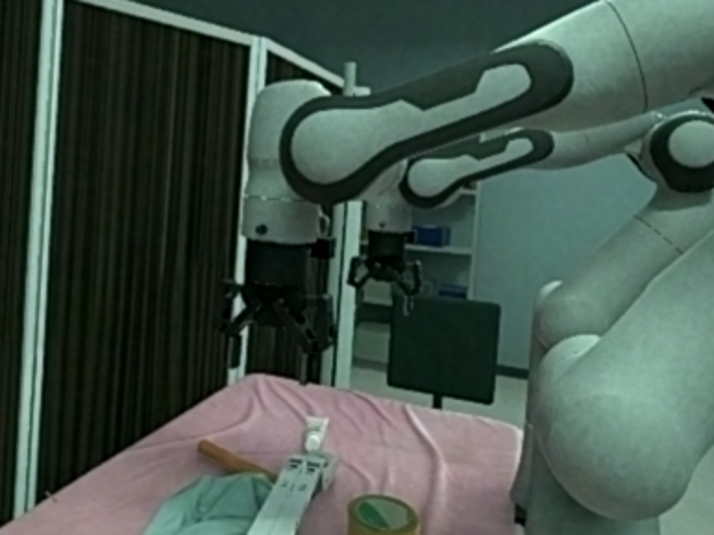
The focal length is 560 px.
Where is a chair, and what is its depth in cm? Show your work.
Position in the image: (463, 339)
Opposite edges: (388, 348), (497, 356)
Size in pixels = sqrt((497 - 388)^2 + (356 - 348)^2) = 109 px
Physical size: about 37.7 cm
Distance from the camera = focal length * physical size / size in pixels = 560 * 37.7 / 109 = 193.7 cm
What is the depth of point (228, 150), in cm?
176.4
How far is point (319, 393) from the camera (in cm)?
147.7
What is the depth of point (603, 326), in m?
0.854
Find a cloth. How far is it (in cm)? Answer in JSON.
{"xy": [217, 519], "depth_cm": 83.9}
